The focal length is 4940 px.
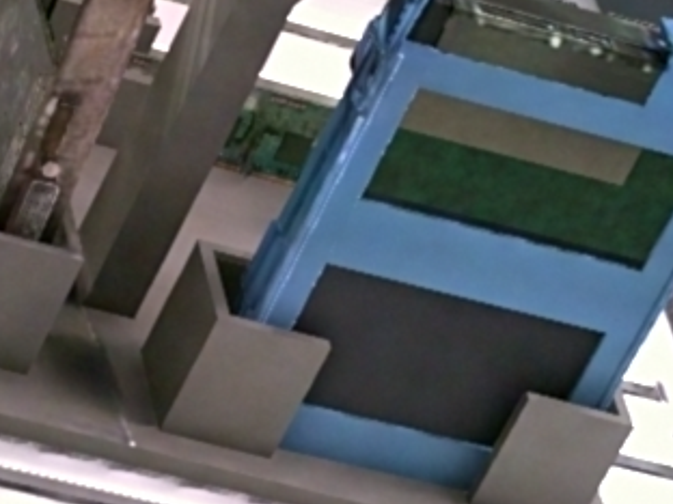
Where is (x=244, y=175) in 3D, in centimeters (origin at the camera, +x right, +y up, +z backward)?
(-2.8, 2.3, -149.1)

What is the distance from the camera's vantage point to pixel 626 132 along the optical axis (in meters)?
1.333

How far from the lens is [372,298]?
53.24 inches

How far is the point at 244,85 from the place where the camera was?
135.7 cm

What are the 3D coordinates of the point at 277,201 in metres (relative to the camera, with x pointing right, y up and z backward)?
(-0.018, 0.015, -1.487)

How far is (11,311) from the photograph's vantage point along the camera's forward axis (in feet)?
4.389

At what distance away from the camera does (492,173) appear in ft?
4.374

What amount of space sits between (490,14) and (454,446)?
145mm

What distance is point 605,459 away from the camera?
1391 millimetres

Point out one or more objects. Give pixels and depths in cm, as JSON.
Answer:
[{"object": "hard drive", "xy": [548, 188], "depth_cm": 134.0}, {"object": "grey parts holder", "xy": [89, 309], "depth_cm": 139.3}]

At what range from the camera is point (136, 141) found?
4.544ft

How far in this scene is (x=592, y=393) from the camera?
4.548ft

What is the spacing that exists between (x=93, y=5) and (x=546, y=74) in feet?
0.400
